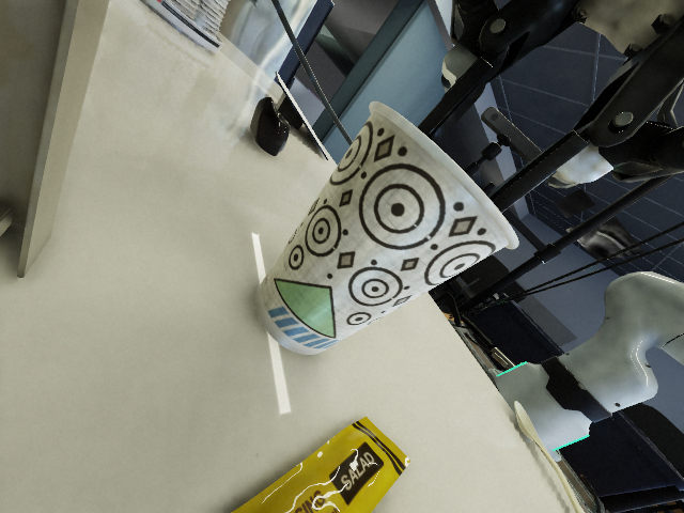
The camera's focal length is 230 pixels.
1. Which one is closer to the lens, the coffee cup at column 431, row 229 or the cream spoon at column 526, row 423, in this image?
coffee cup
2. distance from the power cord at column 320, row 92 to the coffee cup at column 431, row 229, in cm? Digits only.
42.8
3. The surface at column 316, row 388 and the power cord at column 320, row 92: which one is nearer to the camera?
surface at column 316, row 388
4. Is the camera more than 3.8 cm away from the surface at column 593, row 176? Write 1 for yes and 0 for no.
1
5. In this image, which is closer: the surface at column 173, row 73 or the surface at column 417, row 202?
surface at column 417, row 202
